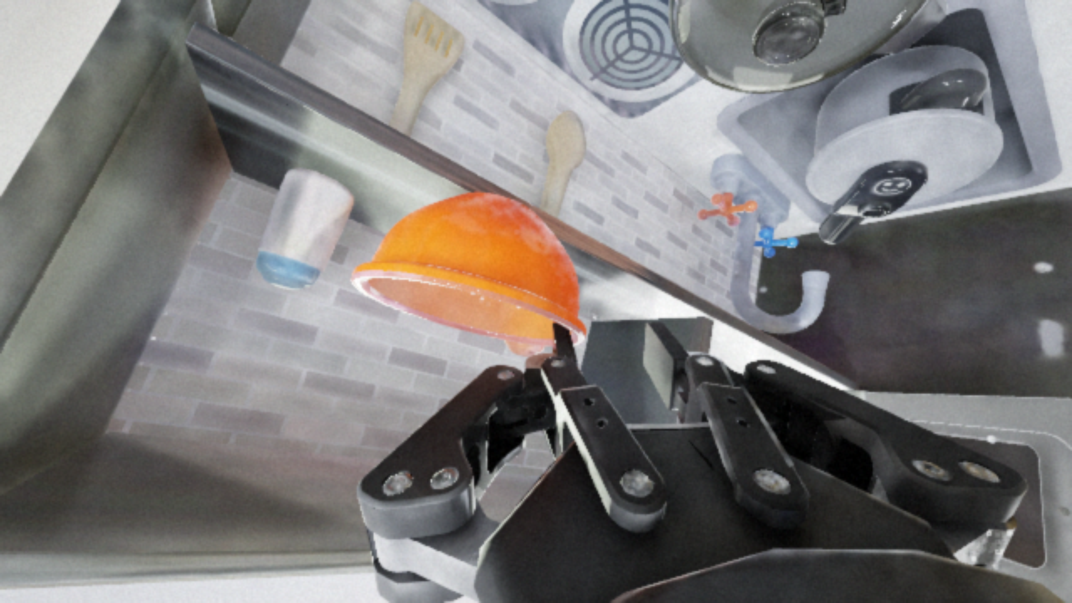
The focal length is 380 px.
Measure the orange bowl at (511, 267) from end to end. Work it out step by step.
Actual span ≈ 8.3 cm
Edges: (383, 238), (579, 287)
Span in the image = sqrt((579 - 383)^2 + (287 - 238)^2) = 202 px
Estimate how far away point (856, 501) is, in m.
0.072
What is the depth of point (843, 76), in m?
0.362
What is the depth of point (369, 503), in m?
0.072
